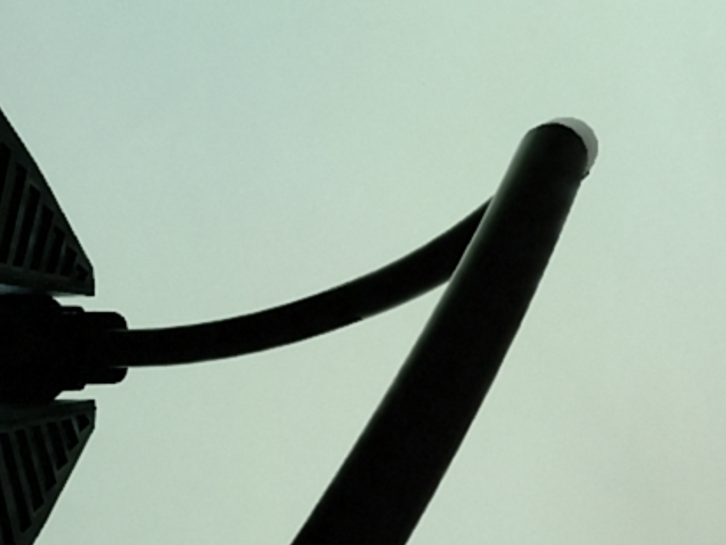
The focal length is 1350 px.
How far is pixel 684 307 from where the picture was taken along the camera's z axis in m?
0.64

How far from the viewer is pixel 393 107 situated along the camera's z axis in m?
0.45

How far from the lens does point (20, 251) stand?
184 mm

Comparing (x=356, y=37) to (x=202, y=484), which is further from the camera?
(x=356, y=37)

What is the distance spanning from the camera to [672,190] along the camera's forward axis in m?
0.63

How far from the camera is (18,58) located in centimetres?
33.2

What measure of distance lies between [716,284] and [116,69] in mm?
397

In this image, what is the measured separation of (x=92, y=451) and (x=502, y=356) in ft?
0.91

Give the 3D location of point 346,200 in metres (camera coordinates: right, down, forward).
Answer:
(-0.005, -0.023, 0.431)

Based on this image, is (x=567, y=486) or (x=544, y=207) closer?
(x=544, y=207)

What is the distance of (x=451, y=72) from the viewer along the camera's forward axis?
48.2 cm

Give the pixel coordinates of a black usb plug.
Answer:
[14,332]

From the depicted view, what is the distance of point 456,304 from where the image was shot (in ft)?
0.27

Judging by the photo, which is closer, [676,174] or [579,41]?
[579,41]

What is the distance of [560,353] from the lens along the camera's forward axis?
537mm

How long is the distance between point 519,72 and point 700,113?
17.4cm

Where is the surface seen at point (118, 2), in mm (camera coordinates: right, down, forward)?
(-62, -69, 358)
